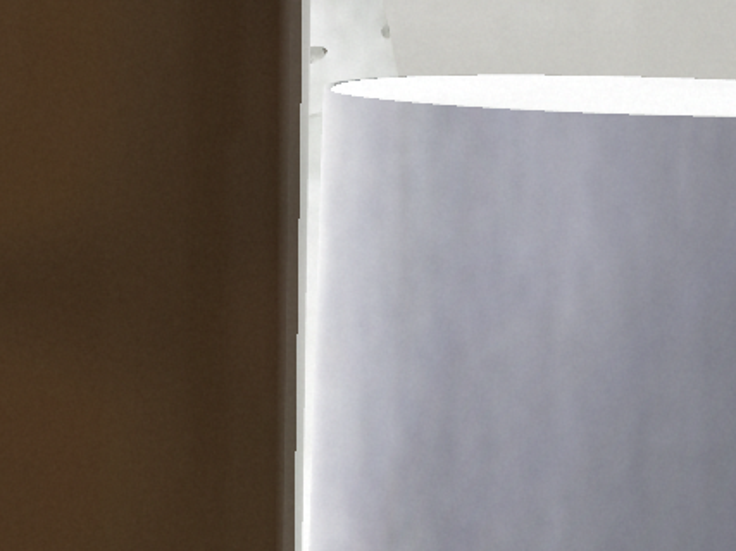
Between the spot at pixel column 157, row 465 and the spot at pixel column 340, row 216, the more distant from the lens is the spot at pixel column 340, row 216.
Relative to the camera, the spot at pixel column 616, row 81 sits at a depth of 0.452m.
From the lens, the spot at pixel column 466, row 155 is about 0.393m away.
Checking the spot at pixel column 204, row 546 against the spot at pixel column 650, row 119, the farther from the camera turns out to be the spot at pixel column 650, row 119.
